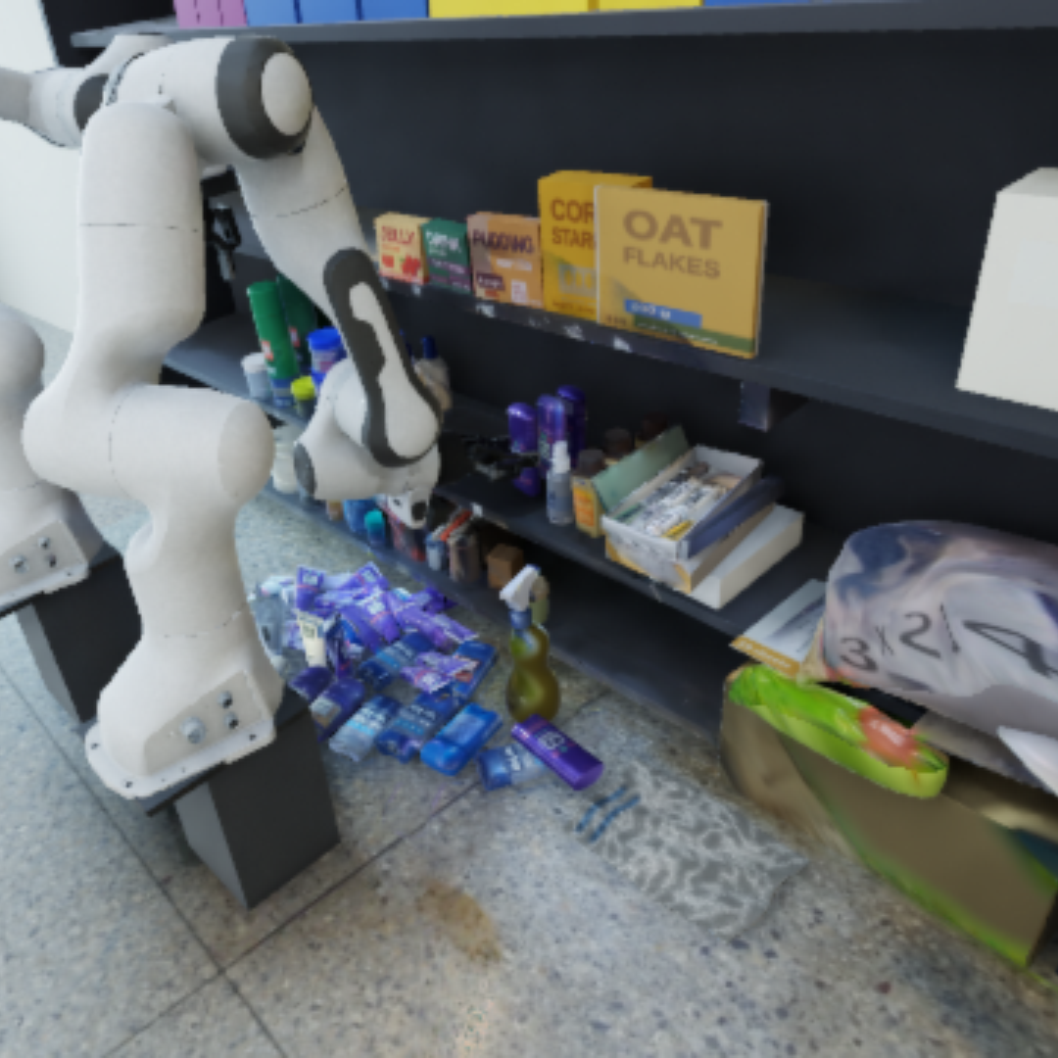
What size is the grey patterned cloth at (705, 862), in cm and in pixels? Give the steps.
Real size ≈ 23.5 cm
Endpoints: (599, 793), (769, 904)
Size in pixels = √((769 − 599)² + (904 − 793)²) = 203 px
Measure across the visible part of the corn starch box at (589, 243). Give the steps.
Real size ≈ 15.5 cm
Endpoints: (584, 316), (595, 173)
Size in pixels = √((595 − 584)² + (316 − 173)²) = 143 px
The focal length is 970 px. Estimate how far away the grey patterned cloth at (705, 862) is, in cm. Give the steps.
Depth = focal length × real size ÷ size in pixels = 970 × 23.5 ÷ 203 = 112.3 cm
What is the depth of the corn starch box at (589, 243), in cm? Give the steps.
Depth = focal length × real size ÷ size in pixels = 970 × 15.5 ÷ 143 = 105.1 cm
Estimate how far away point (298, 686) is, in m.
1.431
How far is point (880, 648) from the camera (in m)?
0.952
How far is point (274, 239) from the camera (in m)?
1.024
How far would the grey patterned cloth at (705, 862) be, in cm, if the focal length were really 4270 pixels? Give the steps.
Depth = focal length × real size ÷ size in pixels = 4270 × 23.5 ÷ 203 = 494.3 cm
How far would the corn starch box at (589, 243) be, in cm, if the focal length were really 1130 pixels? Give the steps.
Depth = focal length × real size ÷ size in pixels = 1130 × 15.5 ÷ 143 = 122.5 cm
